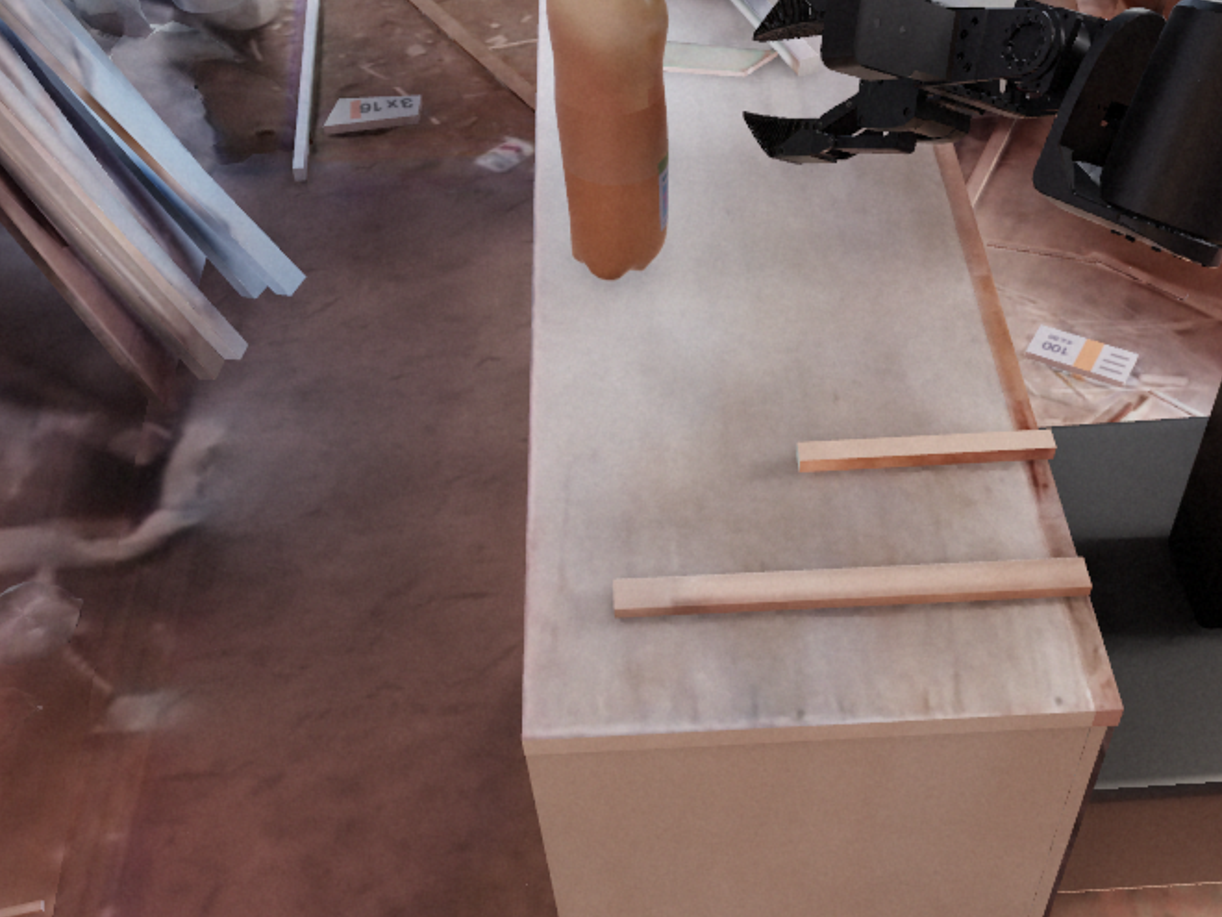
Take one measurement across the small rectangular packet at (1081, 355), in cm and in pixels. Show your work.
Real size ≈ 17.6 cm
Endpoints: (1032, 340), (1131, 371)
Size in pixels = √((1131 − 1032)² + (371 − 340)²) = 104 px
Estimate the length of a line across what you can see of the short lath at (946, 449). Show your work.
Real size ≈ 19.0 cm
Endpoints: (796, 457), (1054, 444)
Size in pixels = √((1054 − 796)² + (457 − 444)²) = 258 px
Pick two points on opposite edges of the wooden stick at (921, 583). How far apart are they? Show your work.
Real size ≈ 32.3 cm
Endpoints: (613, 598), (1088, 576)
Size in pixels = √((1088 − 613)² + (598 − 576)²) = 476 px
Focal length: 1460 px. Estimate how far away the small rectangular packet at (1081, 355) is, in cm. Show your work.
Depth = focal length × real size / size in pixels = 1460 × 17.6 / 104 = 247.1 cm
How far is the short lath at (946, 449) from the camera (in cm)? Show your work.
Depth = focal length × real size / size in pixels = 1460 × 19.0 / 258 = 107.5 cm
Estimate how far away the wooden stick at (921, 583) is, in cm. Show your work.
Depth = focal length × real size / size in pixels = 1460 × 32.3 / 476 = 99.1 cm
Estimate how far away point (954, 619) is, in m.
0.984
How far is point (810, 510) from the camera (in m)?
1.051
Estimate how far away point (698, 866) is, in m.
1.068
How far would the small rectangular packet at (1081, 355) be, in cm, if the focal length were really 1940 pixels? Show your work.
Depth = focal length × real size / size in pixels = 1940 × 17.6 / 104 = 328.3 cm
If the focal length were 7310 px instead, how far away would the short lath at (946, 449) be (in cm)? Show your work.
Depth = focal length × real size / size in pixels = 7310 × 19.0 / 258 = 538.3 cm
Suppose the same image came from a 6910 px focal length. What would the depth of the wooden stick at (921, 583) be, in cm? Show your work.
Depth = focal length × real size / size in pixels = 6910 × 32.3 / 476 = 468.9 cm
